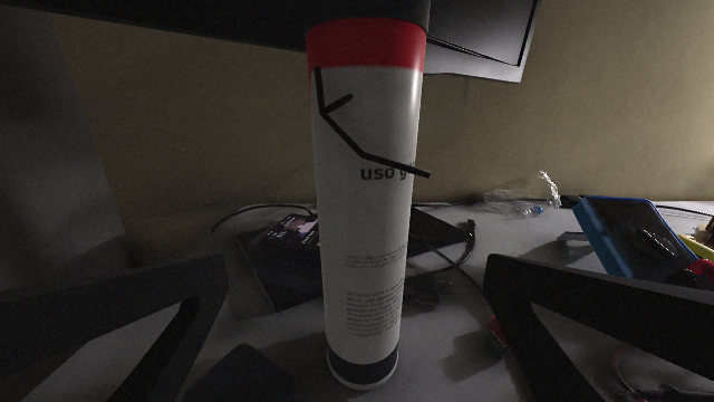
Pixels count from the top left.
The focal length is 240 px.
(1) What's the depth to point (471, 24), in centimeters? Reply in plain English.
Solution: 24.2 centimetres, roughly.
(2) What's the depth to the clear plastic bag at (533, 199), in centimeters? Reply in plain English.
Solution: 41.6 centimetres, roughly.
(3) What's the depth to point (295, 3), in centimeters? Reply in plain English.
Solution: 13.2 centimetres, roughly.
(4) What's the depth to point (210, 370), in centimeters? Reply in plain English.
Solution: 13.9 centimetres, roughly.
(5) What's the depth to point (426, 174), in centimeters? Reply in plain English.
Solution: 8.1 centimetres, roughly.
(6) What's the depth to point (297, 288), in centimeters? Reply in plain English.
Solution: 22.8 centimetres, roughly.
